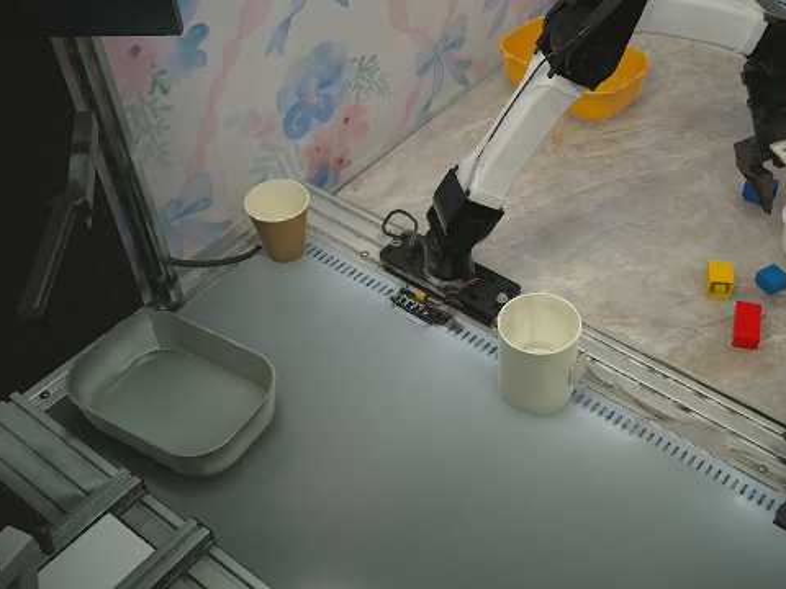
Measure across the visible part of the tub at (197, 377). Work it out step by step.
Physical span ~ 16.9 cm
Opposite edges: (139, 451), (206, 327)
Apparent span = sqrt((206 - 139)**2 + (451 - 327)**2) = 141 px
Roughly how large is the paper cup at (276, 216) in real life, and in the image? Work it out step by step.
Physical span ~ 11.3 cm
Opposite edges: (276, 179), (276, 261)
Apparent span = 261 - 179 = 82 px
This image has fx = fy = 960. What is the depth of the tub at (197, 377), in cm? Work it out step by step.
Distance = focal length * physical span / apparent span = 960 * 16.9 / 141 = 115.1 cm
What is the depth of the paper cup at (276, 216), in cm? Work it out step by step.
Distance = focal length * physical span / apparent span = 960 * 11.3 / 82 = 132.3 cm
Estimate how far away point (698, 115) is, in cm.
160.5
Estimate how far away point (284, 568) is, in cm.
102.5
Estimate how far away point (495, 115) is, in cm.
160.5
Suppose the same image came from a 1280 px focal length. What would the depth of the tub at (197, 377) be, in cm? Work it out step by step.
Distance = focal length * physical span / apparent span = 1280 * 16.9 / 141 = 153.4 cm
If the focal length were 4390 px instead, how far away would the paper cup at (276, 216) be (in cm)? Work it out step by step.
Distance = focal length * physical span / apparent span = 4390 * 11.3 / 82 = 605.0 cm
